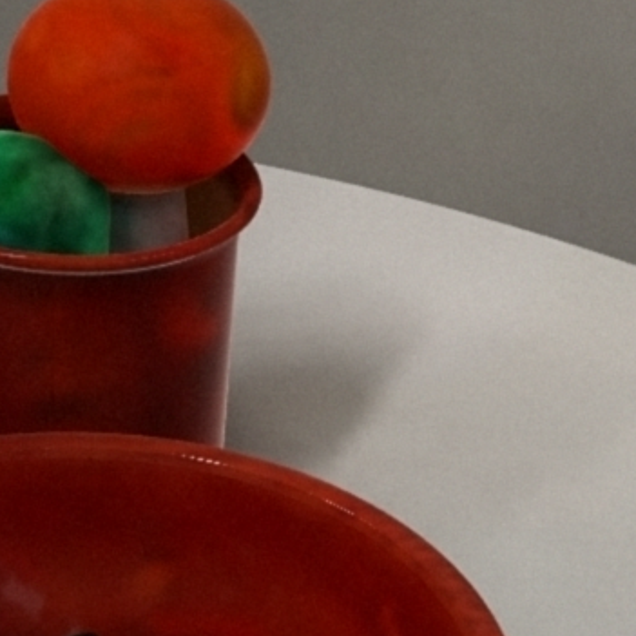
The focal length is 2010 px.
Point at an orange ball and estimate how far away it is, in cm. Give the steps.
Position in the image: (104, 46)
Edge pixels: (38, 7), (247, 148)
Size in pixels = sqrt((247 - 38)^2 + (148 - 7)^2) = 252 px
True size ≈ 5.6 cm
Distance from the camera = focal length * true size / size in pixels = 2010 * 5.6 / 252 = 44.7 cm
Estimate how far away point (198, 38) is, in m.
0.46
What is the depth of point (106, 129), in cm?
45.3
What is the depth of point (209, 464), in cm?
42.5
